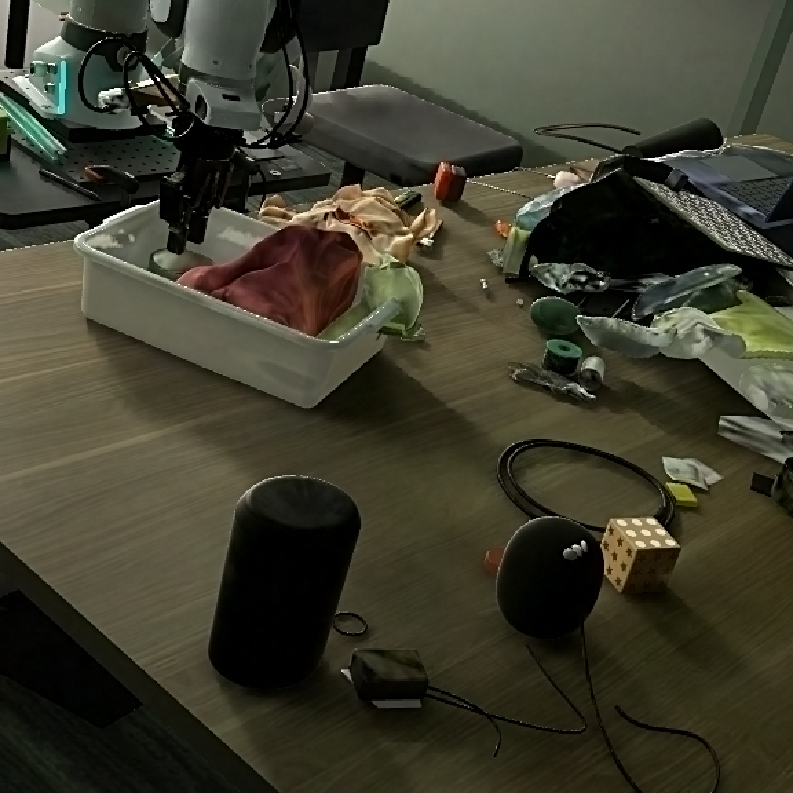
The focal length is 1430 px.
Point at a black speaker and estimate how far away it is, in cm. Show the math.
Location: (291, 518)
Endpoints: (263, 689), (306, 476)
Apparent size = √((306 - 263)² + (689 - 476)²) = 217 px
Actual size ≈ 18.2 cm
Distance from the camera = focal length × actual size / apparent size = 1430 × 18.2 / 217 = 119.9 cm
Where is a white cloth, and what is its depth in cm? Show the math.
Location: (702, 331)
Endpoints: (585, 333), (737, 333)
Apparent size = 737 - 585 = 152 px
Actual size ≈ 19.9 cm
Distance from the camera = focal length × actual size / apparent size = 1430 × 19.9 / 152 = 187.2 cm
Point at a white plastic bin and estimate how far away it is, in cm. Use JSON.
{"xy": [314, 371], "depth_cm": 160.8}
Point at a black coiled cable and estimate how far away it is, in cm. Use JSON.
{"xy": [555, 443], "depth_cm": 169.2}
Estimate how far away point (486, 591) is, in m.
1.409
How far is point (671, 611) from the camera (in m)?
1.455
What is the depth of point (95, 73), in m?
2.068
